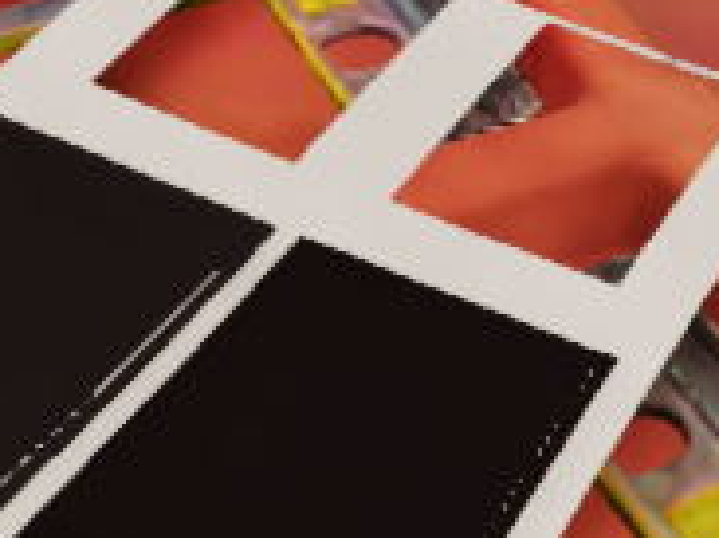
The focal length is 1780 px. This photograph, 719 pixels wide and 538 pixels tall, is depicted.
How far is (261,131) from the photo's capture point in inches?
9.67

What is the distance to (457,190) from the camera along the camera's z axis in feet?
0.722

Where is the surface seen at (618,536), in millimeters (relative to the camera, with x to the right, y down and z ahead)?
(30, 31, 205)

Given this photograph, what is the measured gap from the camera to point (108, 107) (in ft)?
0.742

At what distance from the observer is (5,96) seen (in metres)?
0.227

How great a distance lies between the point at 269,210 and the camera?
21.4cm

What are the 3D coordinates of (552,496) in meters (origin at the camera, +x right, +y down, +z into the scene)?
(0.020, 0.023, 0.183)

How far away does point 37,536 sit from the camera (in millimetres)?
173

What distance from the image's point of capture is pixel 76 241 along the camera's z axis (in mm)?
207

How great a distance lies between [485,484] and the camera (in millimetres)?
182

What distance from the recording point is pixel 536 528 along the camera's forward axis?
0.180m

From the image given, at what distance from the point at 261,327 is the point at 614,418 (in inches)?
1.57

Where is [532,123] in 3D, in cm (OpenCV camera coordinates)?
(2.2, -1.9, 22.9)
